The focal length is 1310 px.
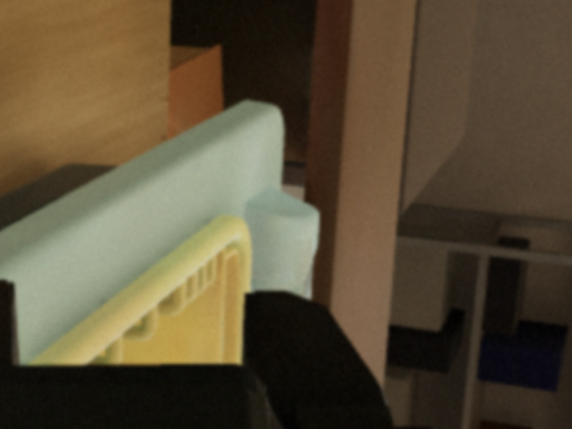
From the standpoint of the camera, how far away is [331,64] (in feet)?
1.882

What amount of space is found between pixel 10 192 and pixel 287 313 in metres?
0.262

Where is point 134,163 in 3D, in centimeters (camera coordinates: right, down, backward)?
(-4.1, -1.4, -35.6)

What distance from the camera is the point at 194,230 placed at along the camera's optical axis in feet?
1.259

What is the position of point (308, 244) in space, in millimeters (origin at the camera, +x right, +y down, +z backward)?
(8, 10, -442)

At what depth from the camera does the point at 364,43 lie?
59.8 centimetres

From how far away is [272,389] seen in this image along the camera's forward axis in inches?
6.48

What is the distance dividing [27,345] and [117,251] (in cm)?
5.1

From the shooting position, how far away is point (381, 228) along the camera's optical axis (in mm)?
697

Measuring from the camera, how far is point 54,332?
0.295 metres

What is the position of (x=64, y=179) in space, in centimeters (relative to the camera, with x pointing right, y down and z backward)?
(-7.6, -1.2, -44.7)

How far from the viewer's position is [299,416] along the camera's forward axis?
0.516 ft

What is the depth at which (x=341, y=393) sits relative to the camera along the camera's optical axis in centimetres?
16.5

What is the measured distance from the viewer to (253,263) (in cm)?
43.7

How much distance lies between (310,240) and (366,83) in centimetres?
18.5
